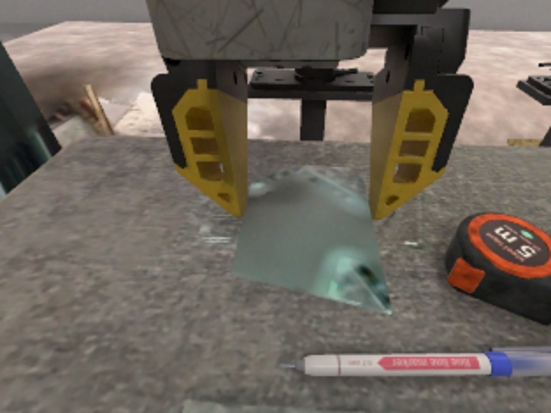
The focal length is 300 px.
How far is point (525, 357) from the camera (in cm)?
15.6
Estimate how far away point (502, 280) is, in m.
0.175
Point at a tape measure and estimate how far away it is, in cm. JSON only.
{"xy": [534, 280], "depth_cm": 16.7}
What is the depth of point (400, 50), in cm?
11.8
